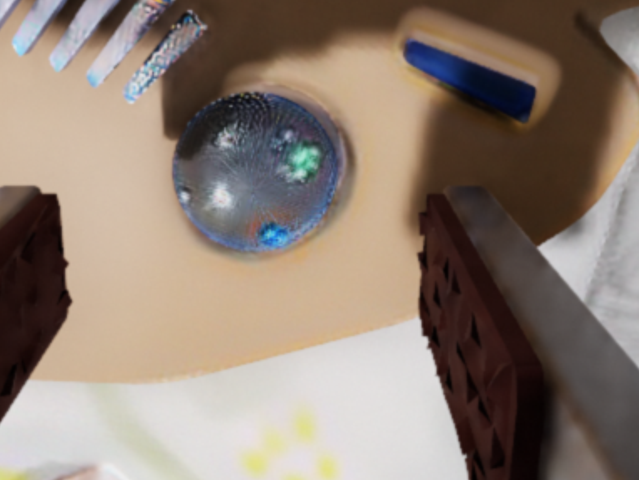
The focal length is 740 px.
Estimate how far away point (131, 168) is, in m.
0.132
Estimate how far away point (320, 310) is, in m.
0.139
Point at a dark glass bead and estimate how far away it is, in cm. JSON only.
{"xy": [243, 154], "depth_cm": 12.0}
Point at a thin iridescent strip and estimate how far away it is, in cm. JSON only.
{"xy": [163, 56], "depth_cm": 12.3}
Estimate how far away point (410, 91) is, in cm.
12.8
